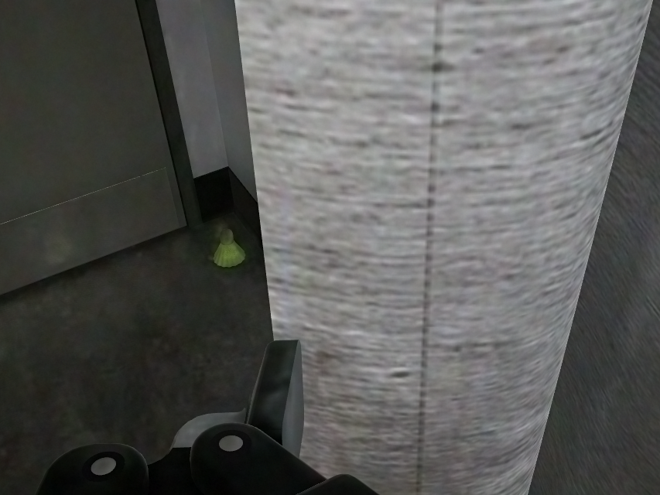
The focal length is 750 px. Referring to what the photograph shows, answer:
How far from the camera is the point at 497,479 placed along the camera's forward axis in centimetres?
20.7

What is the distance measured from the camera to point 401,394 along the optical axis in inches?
7.09

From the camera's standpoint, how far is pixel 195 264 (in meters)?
1.97

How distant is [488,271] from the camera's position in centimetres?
15.7

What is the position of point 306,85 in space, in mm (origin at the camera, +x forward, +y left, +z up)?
(136, 4, 30)

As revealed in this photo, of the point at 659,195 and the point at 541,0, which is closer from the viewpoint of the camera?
the point at 541,0

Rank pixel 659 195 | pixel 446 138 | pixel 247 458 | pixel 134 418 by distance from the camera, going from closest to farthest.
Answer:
pixel 247 458 < pixel 446 138 < pixel 659 195 < pixel 134 418

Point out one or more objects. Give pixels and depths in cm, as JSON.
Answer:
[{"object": "shuttlecock", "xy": [227, 251], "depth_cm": 194.5}]

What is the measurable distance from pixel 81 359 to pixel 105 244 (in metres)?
0.35

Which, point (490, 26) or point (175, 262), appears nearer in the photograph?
point (490, 26)

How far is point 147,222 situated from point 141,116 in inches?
12.44

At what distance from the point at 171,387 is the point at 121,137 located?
0.61m

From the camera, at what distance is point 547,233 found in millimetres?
155

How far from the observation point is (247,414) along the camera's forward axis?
13.3 cm

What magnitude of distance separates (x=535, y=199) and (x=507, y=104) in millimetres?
24

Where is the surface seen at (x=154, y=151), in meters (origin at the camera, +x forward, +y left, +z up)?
(1.881, 0.441, 0.240)

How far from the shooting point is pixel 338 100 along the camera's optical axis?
13.6 cm

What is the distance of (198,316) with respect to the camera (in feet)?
6.01
